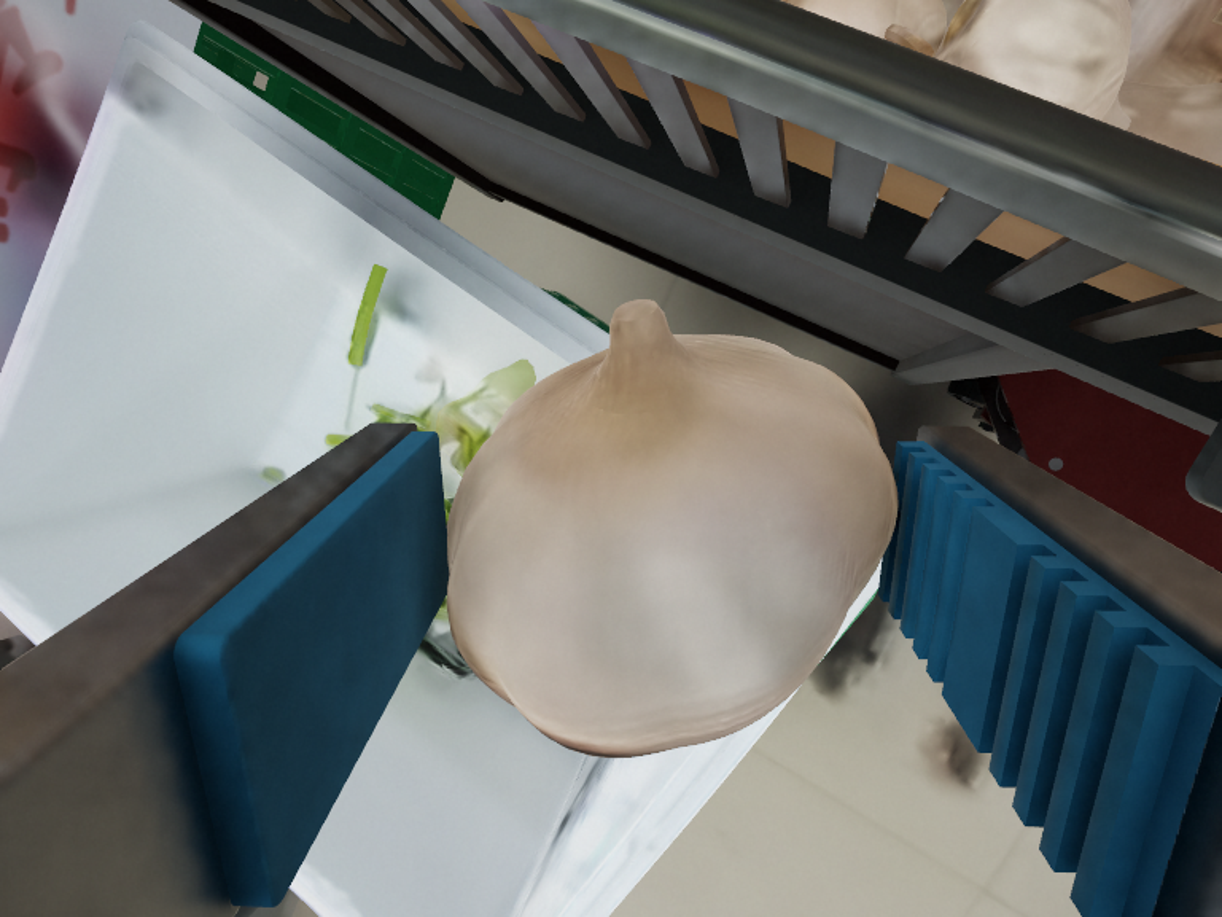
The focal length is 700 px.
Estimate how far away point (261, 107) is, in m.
0.46
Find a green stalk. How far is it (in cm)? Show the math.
Position in the image: (361, 317)
Edges: (353, 364), (379, 265)
Apparent span = √((379 - 353)² + (364 - 265)²) = 102 px
Physical span ≈ 10.8 cm
Distance = focal length × physical span / apparent span = 700 × 10.8 / 102 = 74.1 cm
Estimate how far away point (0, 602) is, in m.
0.56
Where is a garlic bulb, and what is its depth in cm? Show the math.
Position in the image: (751, 470)
Edges: (531, 723), (790, 354)
Apparent span = √((790 - 531)² + (723 - 354)²) = 451 px
Physical span ≈ 5.0 cm
Distance = focal length × physical span / apparent span = 700 × 5.0 / 451 = 7.8 cm
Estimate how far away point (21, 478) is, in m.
0.59
